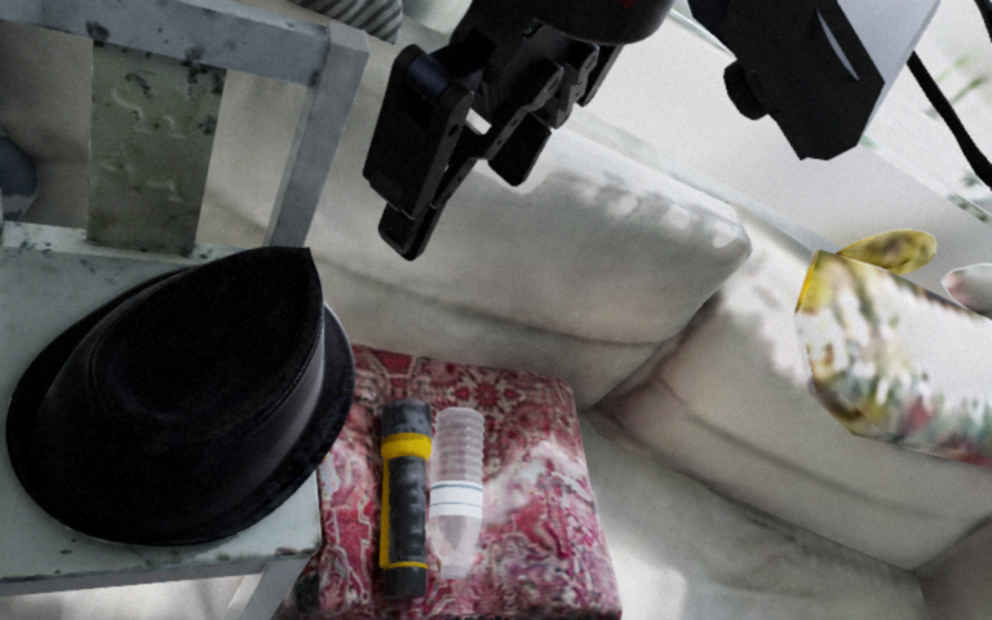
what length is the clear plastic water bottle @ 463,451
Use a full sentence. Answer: Based on the photo, the length of the clear plastic water bottle @ 463,451 is estimated at 18.0 centimeters.
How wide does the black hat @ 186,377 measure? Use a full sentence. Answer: The span of the black hat @ 186,377 from edge to edge is 26.0 centimeters.
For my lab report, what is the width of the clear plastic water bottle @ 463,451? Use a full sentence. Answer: Measured across, the clear plastic water bottle @ 463,451 comes to 6.1 centimeters.
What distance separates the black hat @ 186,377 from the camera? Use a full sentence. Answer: Looking through the camera, the black hat @ 186,377 is about 46.9 centimeters away.
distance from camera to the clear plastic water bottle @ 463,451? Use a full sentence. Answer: The clear plastic water bottle @ 463,451 lies at roughly 85.4 centimeters from the camera.
